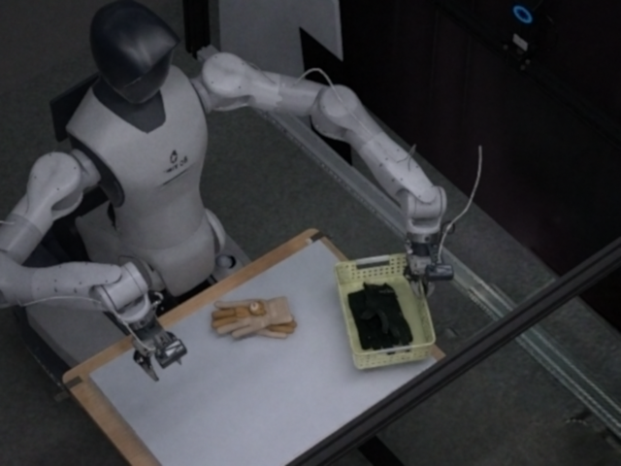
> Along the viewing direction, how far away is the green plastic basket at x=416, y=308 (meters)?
4.10 m
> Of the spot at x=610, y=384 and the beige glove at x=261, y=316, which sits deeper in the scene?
the spot at x=610, y=384
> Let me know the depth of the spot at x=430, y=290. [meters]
4.03 m
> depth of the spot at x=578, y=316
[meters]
4.92 m
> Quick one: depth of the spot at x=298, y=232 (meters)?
5.11 m
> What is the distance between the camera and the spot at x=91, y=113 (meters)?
3.79 m
